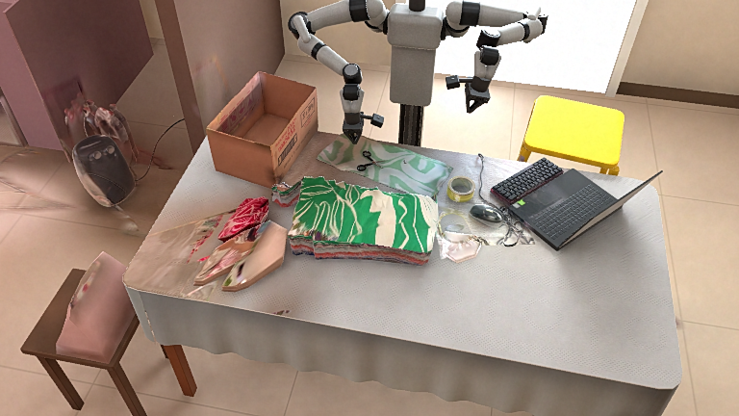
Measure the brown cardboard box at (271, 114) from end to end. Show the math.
Physical size ≈ 46.5 cm
Endpoints: (228, 175), (296, 80)
Apparent size = √((296 - 228)² + (175 - 80)²) = 117 px
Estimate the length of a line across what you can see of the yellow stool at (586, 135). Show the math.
Physical size ≈ 37.5 cm
Endpoints: (527, 127), (621, 141)
Apparent size = √((621 - 527)² + (141 - 127)²) = 95 px
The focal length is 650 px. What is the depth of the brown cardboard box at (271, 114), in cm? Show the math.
Depth = focal length × physical size / apparent size = 650 × 46.5 / 117 = 258.3 cm
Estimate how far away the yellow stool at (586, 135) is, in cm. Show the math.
Depth = focal length × physical size / apparent size = 650 × 37.5 / 95 = 256.6 cm
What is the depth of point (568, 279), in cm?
217.1
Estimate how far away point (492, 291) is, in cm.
213.5
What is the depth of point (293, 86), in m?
2.59
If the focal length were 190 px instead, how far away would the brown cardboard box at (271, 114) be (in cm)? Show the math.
Depth = focal length × physical size / apparent size = 190 × 46.5 / 117 = 75.5 cm
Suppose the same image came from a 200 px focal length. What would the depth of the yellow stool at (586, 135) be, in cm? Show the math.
Depth = focal length × physical size / apparent size = 200 × 37.5 / 95 = 78.9 cm
